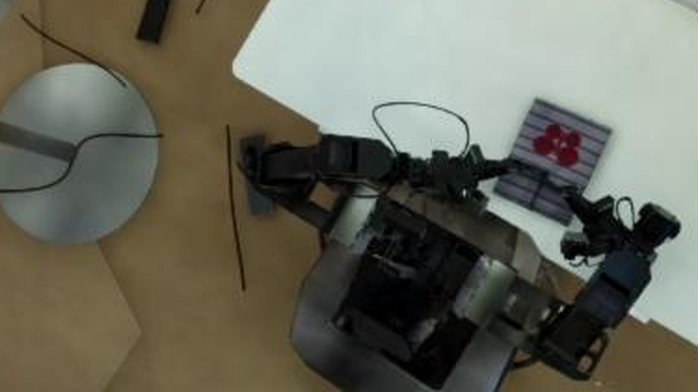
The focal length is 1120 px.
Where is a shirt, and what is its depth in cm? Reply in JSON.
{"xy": [540, 153], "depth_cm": 231.6}
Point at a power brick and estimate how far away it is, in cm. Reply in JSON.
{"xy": [161, 0], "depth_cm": 343.9}
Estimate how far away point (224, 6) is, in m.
3.412
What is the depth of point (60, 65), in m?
3.533
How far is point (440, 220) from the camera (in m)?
2.922
